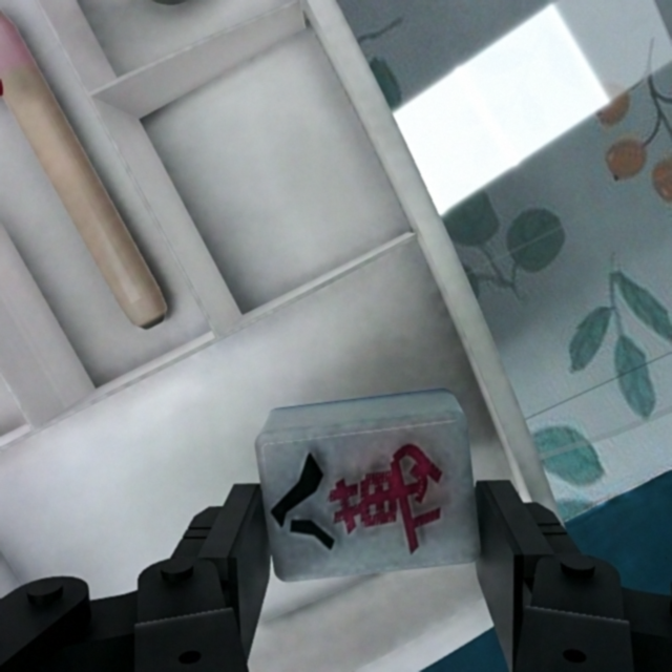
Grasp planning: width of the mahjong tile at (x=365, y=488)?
4.3 centimeters
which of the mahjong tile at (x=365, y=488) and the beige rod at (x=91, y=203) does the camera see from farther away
the beige rod
